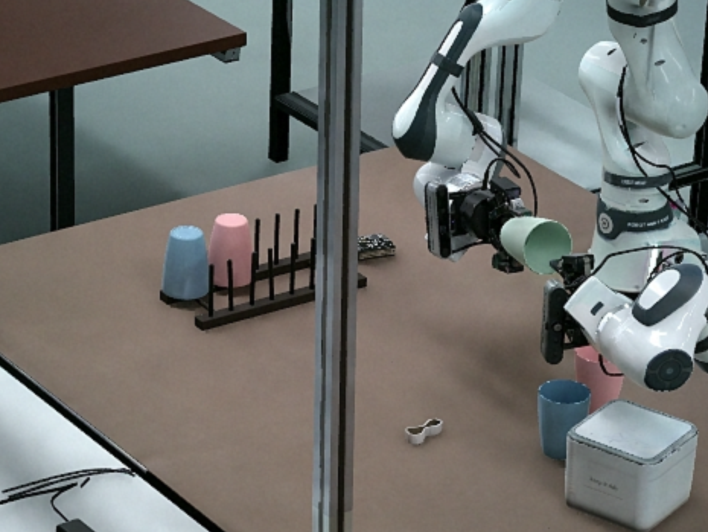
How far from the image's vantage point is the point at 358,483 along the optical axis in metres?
4.50

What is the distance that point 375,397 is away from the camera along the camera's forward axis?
4740 millimetres

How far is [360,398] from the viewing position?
4734mm

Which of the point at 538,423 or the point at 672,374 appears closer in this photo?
the point at 672,374

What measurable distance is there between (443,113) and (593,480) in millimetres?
664

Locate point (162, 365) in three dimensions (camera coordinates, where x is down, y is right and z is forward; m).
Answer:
(0.156, -0.302, 4.811)

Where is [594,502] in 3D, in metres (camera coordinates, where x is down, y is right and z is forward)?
(0.341, 0.348, 4.414)

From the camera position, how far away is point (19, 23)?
6.11m

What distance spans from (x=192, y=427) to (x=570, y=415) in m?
0.57

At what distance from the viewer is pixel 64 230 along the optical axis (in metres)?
5.24

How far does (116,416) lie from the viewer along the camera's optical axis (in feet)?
15.27

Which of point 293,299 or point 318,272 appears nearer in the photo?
point 318,272

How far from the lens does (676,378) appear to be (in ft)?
13.75

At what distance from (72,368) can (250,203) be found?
689 millimetres

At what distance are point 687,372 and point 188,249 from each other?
1.07m

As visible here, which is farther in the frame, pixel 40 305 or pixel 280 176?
pixel 280 176

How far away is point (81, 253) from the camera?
516.3 centimetres
